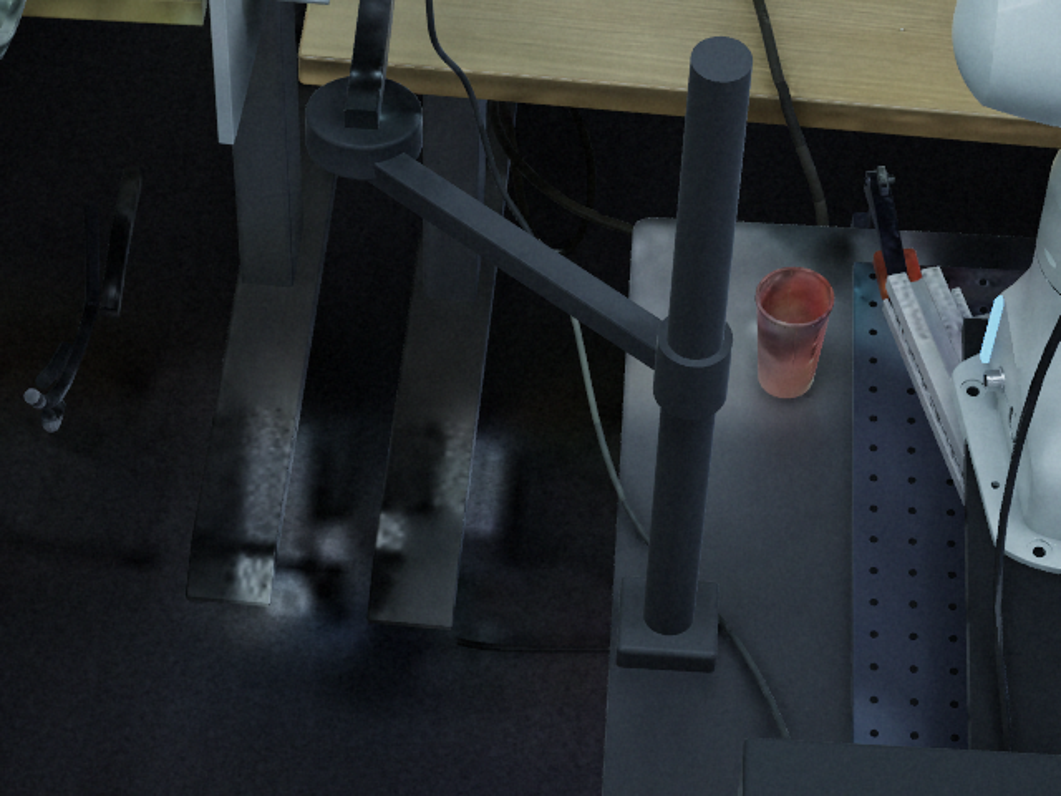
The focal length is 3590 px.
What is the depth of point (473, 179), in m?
3.232
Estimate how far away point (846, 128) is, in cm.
257.4
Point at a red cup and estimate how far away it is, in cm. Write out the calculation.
Position in the image: (781, 334)
Endpoints: (758, 332), (825, 332)
Size in pixels = 825 - 758 = 67 px
Real size ≈ 4.5 cm
Depth = focal length · real size / size in pixels = 3590 · 4.5 / 67 = 241.1 cm
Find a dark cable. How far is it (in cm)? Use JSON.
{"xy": [818, 198], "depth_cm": 257.6}
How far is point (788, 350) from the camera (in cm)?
238.8
